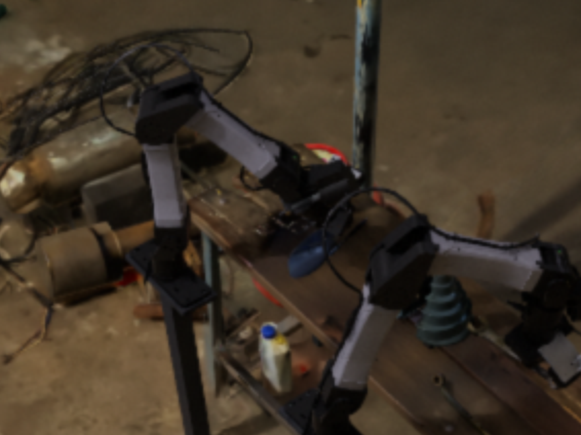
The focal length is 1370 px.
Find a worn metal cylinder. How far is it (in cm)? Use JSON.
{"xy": [54, 169], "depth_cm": 340.2}
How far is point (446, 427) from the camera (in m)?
2.380
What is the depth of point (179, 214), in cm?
251.3
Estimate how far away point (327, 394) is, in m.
2.258
